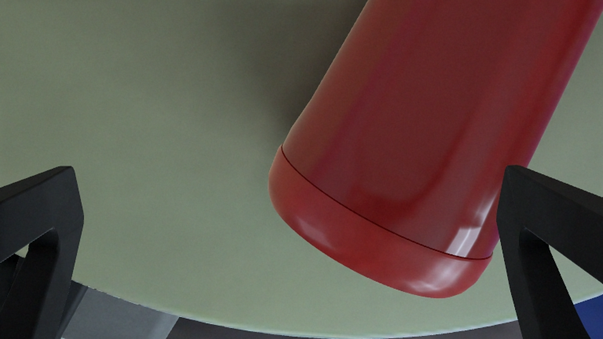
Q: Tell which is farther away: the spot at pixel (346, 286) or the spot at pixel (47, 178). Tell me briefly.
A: The spot at pixel (346, 286) is deeper.
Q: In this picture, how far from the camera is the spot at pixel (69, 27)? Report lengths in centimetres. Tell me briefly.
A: Approximately 24.8 centimeters.
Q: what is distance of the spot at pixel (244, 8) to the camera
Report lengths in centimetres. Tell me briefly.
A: Looks like 25.6 centimeters.
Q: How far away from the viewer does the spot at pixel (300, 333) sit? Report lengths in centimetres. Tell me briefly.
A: The spot at pixel (300, 333) sits about 33.7 centimeters away.
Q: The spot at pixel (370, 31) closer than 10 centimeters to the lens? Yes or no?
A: no
